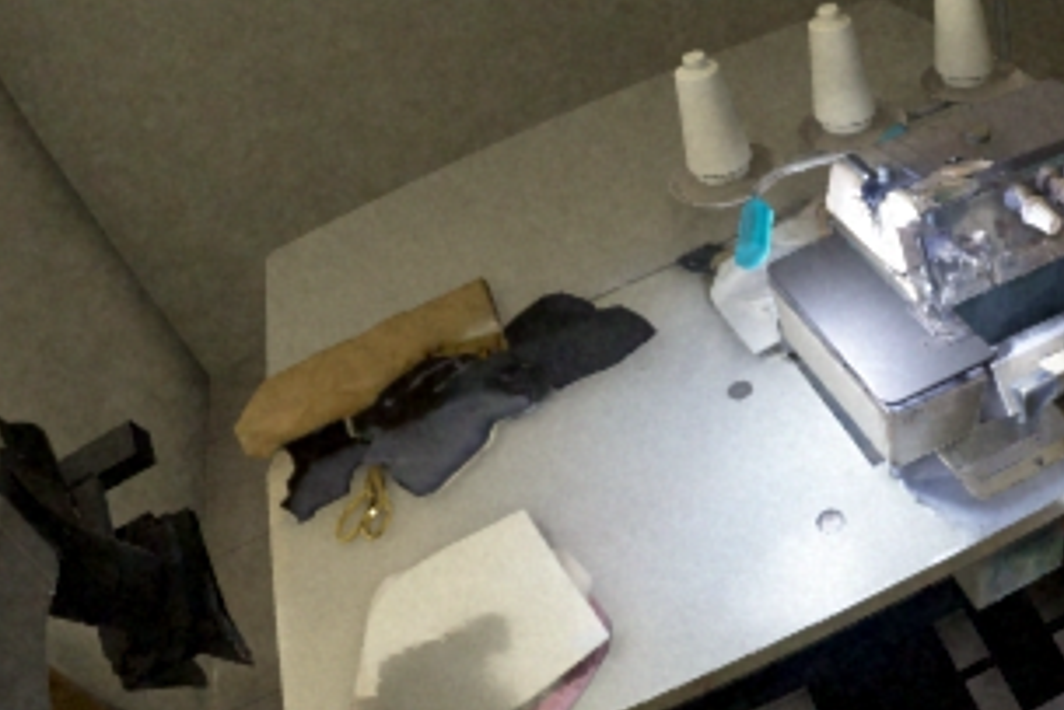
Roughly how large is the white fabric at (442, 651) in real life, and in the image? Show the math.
Physical size ~ 18.7 cm
Edge pixels: (378, 695), (563, 572)
Size in the image = sqrt((563 - 378)**2 + (695 - 572)**2) = 222 px
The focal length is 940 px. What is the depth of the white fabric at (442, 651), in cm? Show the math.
Distance = focal length * physical size / size in the image = 940 * 18.7 / 222 = 79.2 cm
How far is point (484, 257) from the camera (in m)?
1.19
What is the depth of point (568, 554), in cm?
81.7
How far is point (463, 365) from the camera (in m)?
1.01
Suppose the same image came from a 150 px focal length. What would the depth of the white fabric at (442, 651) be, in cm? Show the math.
Distance = focal length * physical size / size in the image = 150 * 18.7 / 222 = 12.6 cm
